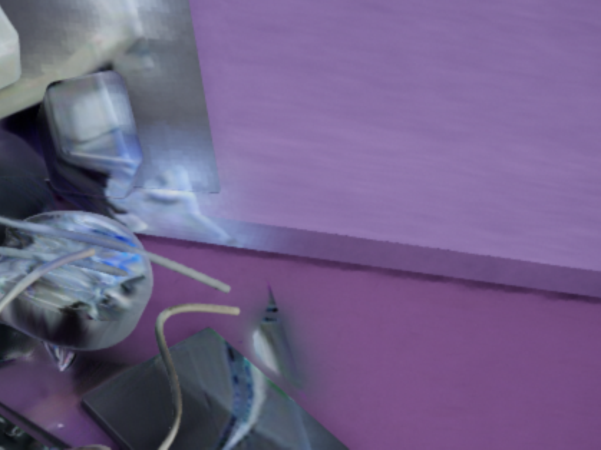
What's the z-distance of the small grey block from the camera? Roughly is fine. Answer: 1.3 metres
